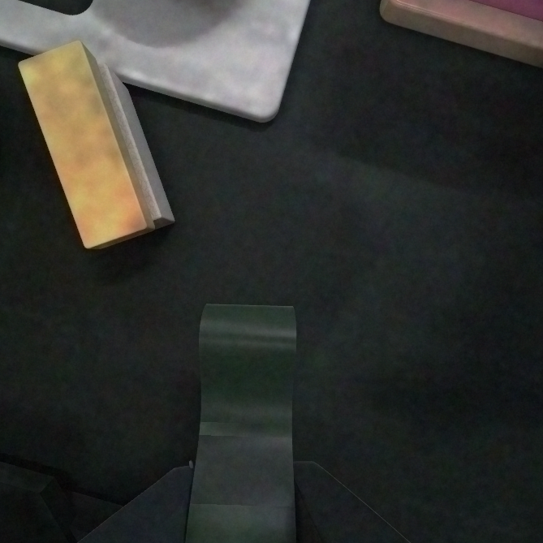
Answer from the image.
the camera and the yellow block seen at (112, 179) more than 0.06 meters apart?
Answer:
yes
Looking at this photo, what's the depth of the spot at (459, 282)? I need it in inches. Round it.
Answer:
6
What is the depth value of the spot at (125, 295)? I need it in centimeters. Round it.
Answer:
15
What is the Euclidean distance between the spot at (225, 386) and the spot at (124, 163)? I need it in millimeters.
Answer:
95
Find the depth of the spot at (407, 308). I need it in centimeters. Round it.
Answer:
15
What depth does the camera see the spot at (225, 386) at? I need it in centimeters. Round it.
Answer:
6
